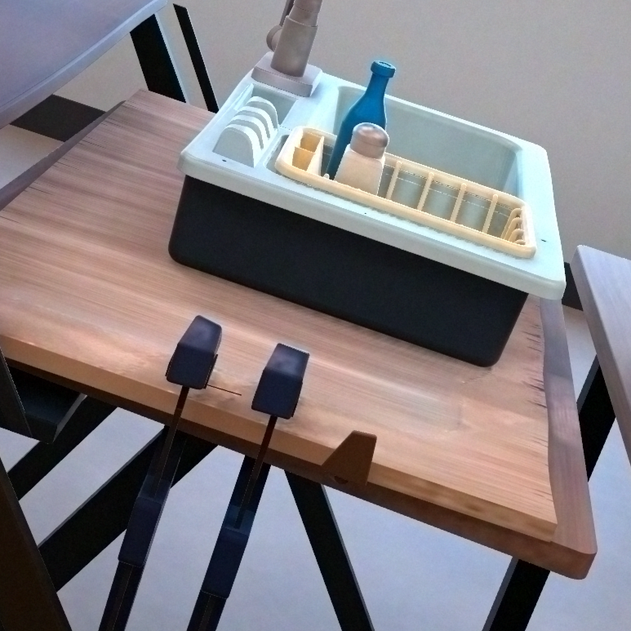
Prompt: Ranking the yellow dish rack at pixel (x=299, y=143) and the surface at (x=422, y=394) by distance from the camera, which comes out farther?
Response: the yellow dish rack at pixel (x=299, y=143)

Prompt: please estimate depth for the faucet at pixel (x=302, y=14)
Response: ~47.7 inches

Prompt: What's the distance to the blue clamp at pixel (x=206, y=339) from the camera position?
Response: ~31.7 inches

